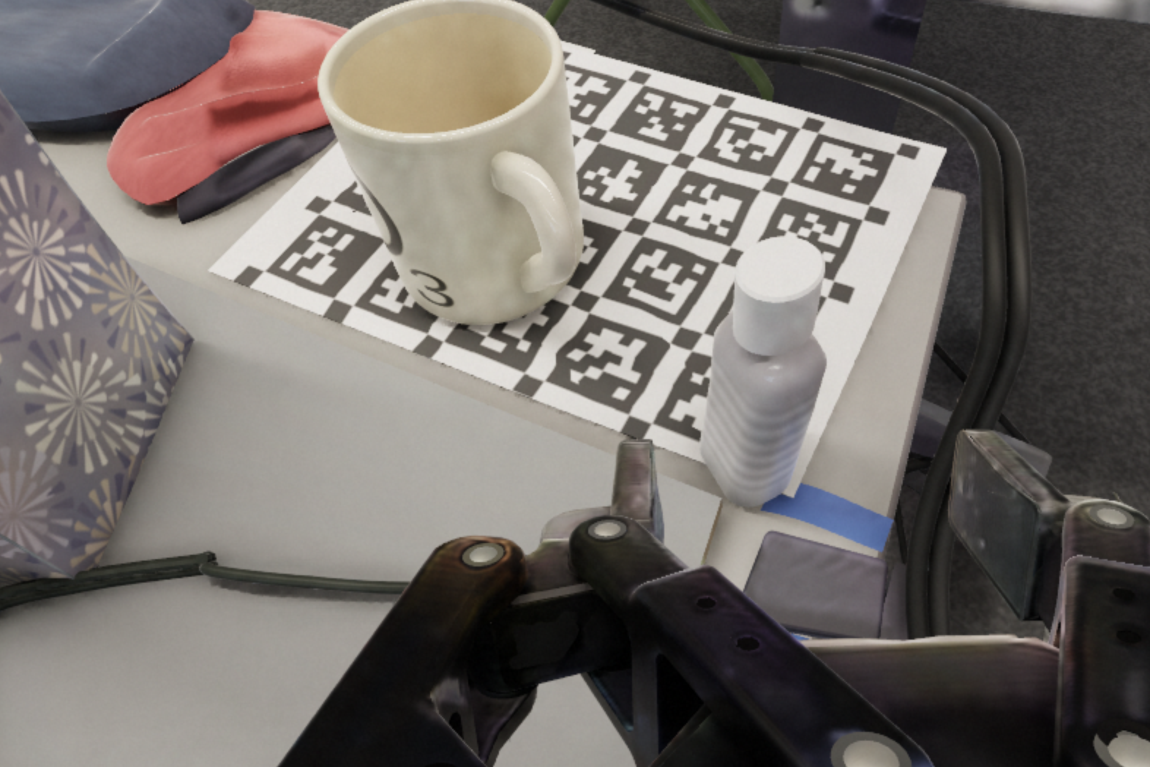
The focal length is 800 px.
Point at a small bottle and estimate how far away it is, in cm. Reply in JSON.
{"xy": [765, 422], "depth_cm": 24.1}
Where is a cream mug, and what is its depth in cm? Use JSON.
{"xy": [485, 94], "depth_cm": 33.6}
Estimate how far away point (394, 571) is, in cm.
27.5
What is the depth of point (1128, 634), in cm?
8.9
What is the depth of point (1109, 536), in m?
0.116
